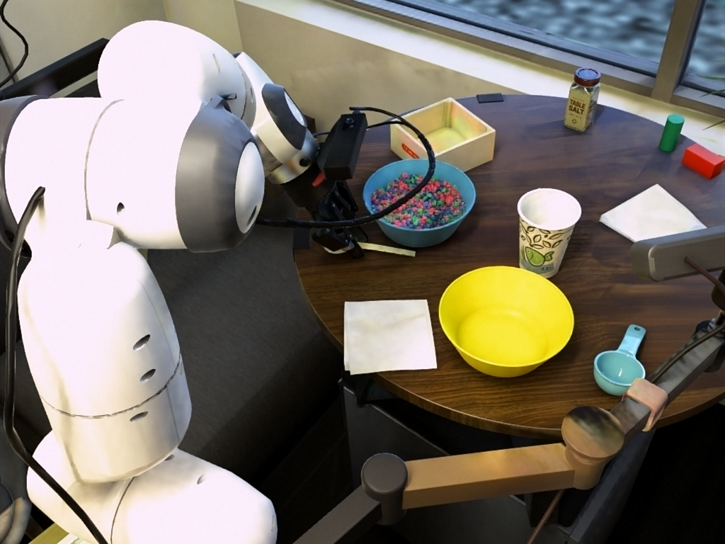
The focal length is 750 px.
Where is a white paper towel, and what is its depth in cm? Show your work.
Pixel: (401, 326)
Opposite edges: (344, 338), (432, 334)
Apparent size = sqrt((432 - 344)^2 + (338 - 334)^2) = 88 px
Actual size ≈ 12.4 cm
Depth = focal length * actual size / apparent size = 750 * 12.4 / 88 = 105.7 cm
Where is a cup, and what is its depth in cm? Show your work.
Pixel: (541, 241)
Opposite edges: (519, 220), (568, 240)
Apparent size = sqrt((568 - 519)^2 + (240 - 220)^2) = 53 px
Actual size ≈ 7.5 cm
Depth = focal length * actual size / apparent size = 750 * 7.5 / 53 = 106.1 cm
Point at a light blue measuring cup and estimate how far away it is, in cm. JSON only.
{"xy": [609, 374], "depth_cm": 99.2}
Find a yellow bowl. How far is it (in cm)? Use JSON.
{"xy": [509, 323], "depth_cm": 105.9}
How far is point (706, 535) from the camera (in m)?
1.885
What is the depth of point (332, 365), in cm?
209.3
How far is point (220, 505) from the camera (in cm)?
65.8
